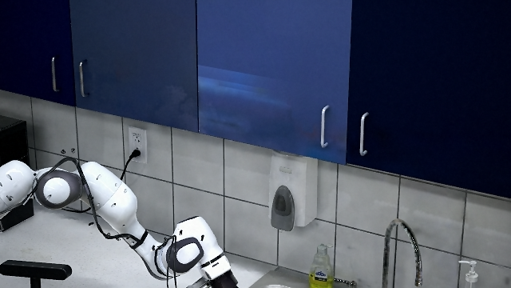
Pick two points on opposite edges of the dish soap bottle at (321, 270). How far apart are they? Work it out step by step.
Physical size ≈ 7.5 cm
Edges: (309, 270), (333, 270)
Size in pixels = 333 − 309 = 24 px
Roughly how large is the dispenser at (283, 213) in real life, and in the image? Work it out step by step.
Physical size ≈ 14.1 cm
Edges: (283, 185), (283, 230)
Size in pixels = 230 − 185 = 45 px
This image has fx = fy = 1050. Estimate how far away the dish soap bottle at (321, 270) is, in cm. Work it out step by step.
Distance from the camera = focal length × physical size ÷ size in pixels = 1050 × 7.5 ÷ 24 = 328.1 cm
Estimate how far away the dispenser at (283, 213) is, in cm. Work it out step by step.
Distance from the camera = focal length × physical size ÷ size in pixels = 1050 × 14.1 ÷ 45 = 329.0 cm
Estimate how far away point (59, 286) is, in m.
3.272
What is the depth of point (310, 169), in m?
3.155
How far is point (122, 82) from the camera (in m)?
2.996
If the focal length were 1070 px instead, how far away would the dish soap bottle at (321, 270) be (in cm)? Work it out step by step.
Distance from the camera = focal length × physical size ÷ size in pixels = 1070 × 7.5 ÷ 24 = 334.4 cm
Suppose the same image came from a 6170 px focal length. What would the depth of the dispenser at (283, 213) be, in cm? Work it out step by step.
Distance from the camera = focal length × physical size ÷ size in pixels = 6170 × 14.1 ÷ 45 = 1933.3 cm
